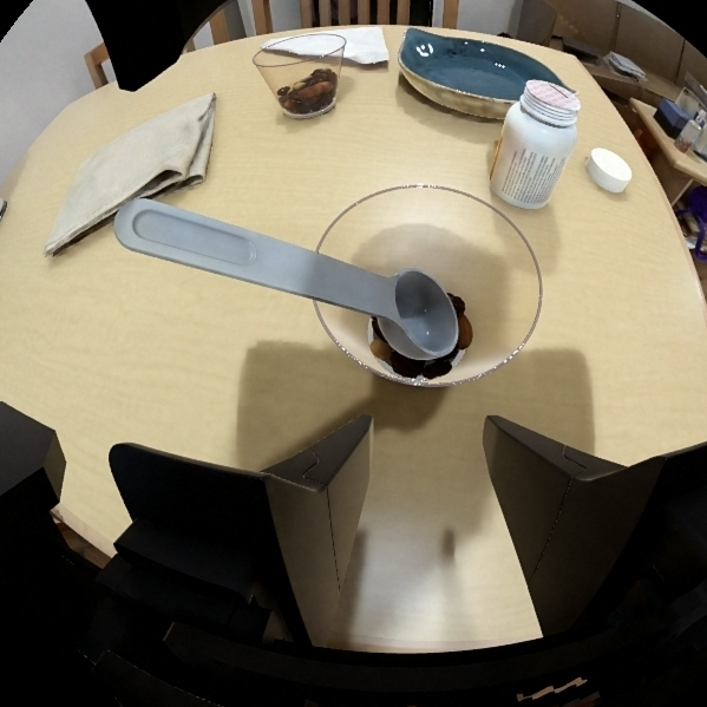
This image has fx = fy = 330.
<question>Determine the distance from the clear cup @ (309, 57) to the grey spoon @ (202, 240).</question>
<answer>30.3 cm</answer>
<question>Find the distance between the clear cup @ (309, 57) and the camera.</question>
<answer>23.7 cm</answer>
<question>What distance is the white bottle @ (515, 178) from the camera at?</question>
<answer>17.7 cm</answer>
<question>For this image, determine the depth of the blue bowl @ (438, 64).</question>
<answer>26.2 cm</answer>
